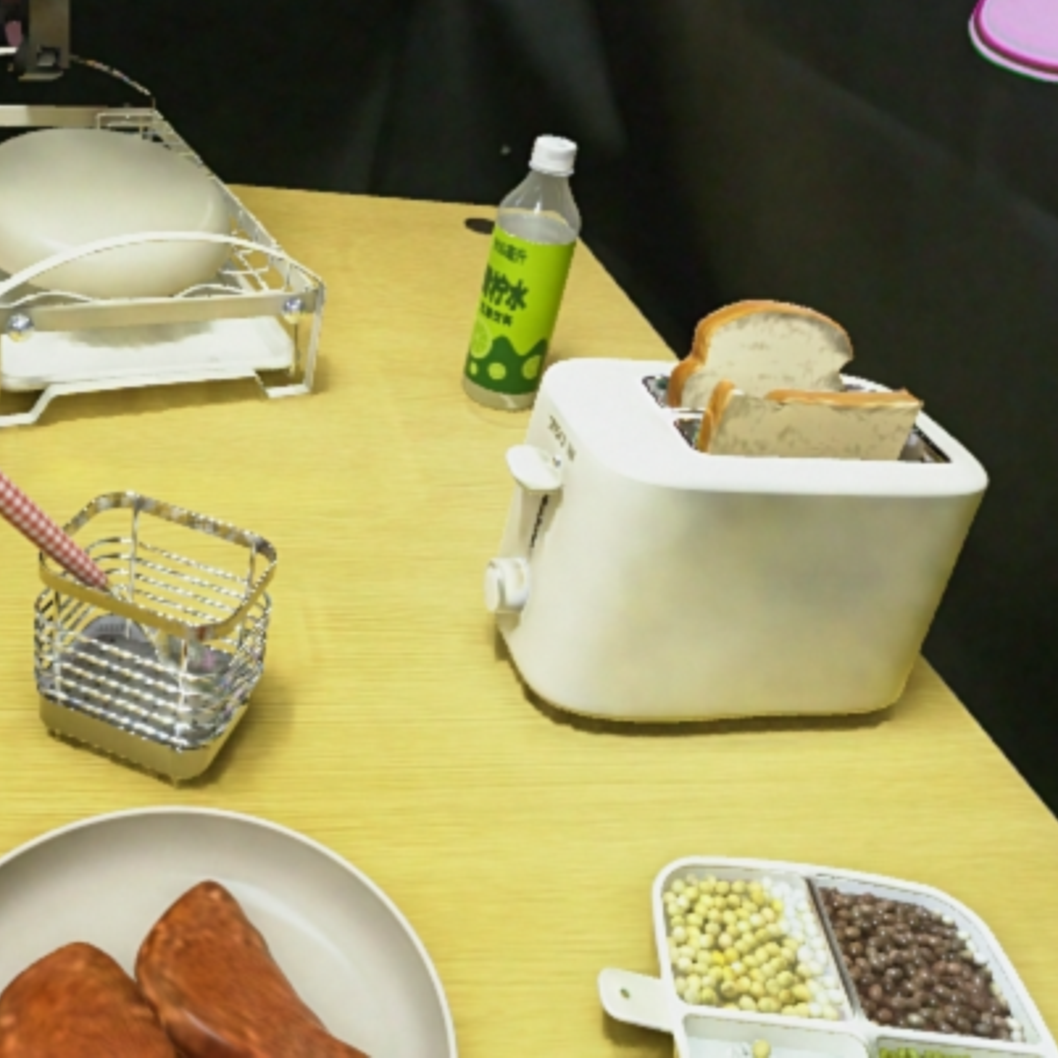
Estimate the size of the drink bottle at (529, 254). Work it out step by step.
True size ≈ 19.0 cm
Edges: (491, 407), (550, 171)
Apparent size = √((550 - 491)² + (407 - 171)²) = 243 px
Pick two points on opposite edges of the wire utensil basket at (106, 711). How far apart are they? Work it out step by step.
True size ≈ 12.1 cm
Edges: (105, 749), (184, 511)
Apparent size = √((184 - 105)² + (749 - 511)²) = 251 px
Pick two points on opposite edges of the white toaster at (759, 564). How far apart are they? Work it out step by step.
True size ≈ 23.4 cm
Edges: (507, 516), (939, 599)
Apparent size = √((939 - 507)² + (599 - 516)²) = 440 px
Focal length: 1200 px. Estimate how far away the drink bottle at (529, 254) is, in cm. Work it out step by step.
Depth = focal length · true size / apparent size = 1200 · 19.0 / 243 = 93.8 cm
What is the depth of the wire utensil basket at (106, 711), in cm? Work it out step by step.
Depth = focal length · true size / apparent size = 1200 · 12.1 / 251 = 57.8 cm
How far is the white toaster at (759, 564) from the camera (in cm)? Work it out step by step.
Depth = focal length · true size / apparent size = 1200 · 23.4 / 440 = 63.8 cm
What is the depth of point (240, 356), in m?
0.94
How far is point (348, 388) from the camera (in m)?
0.95
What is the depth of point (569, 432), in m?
0.61
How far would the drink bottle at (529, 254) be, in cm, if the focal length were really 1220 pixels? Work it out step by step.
Depth = focal length · true size / apparent size = 1220 · 19.0 / 243 = 95.4 cm
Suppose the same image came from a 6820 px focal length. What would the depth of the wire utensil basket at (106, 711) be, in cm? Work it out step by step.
Depth = focal length · true size / apparent size = 6820 · 12.1 / 251 = 328.8 cm
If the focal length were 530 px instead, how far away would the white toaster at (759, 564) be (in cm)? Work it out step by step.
Depth = focal length · true size / apparent size = 530 · 23.4 / 440 = 28.2 cm
